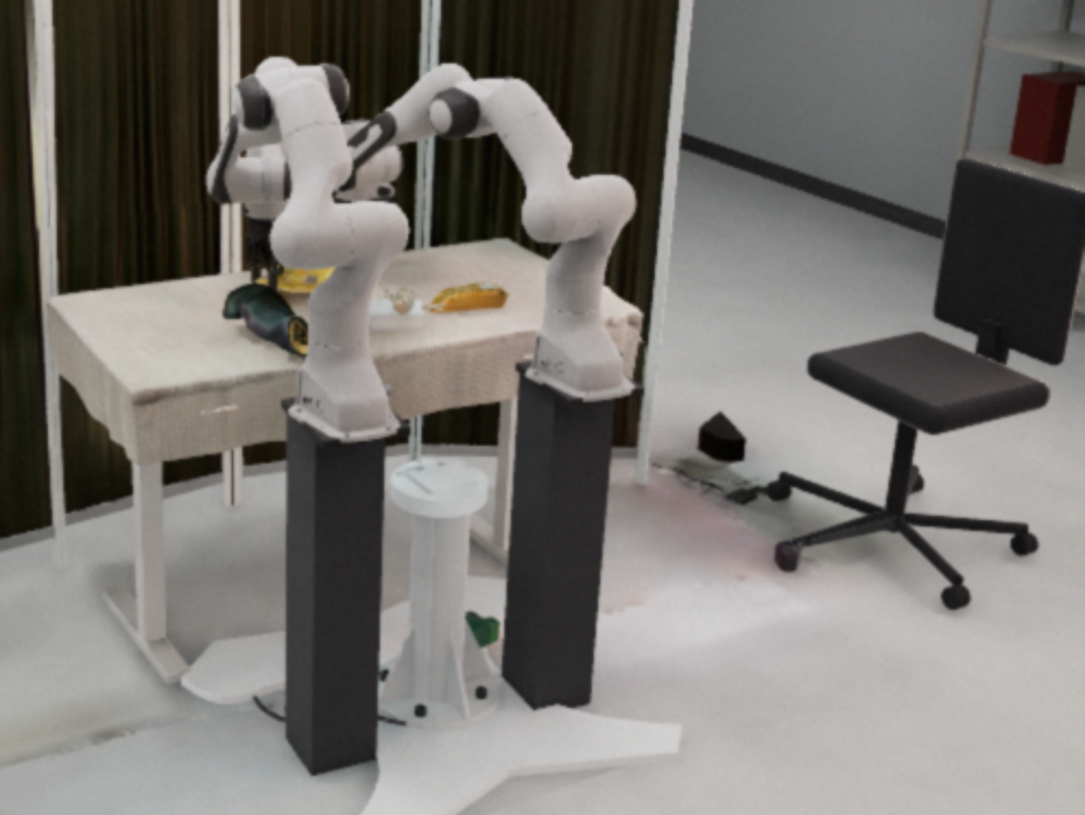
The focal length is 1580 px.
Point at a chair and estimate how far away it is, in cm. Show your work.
Pixel: (1027, 287)
Edge pixels: (820, 351), (1047, 403)
Apparent size = √((1047 − 820)² + (403 − 351)²) = 233 px
Real size ≈ 54.7 cm
Distance from the camera = focal length × real size ÷ apparent size = 1580 × 54.7 ÷ 233 = 370.9 cm
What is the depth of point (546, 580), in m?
3.182
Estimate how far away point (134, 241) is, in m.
3.702
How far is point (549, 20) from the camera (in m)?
3.902
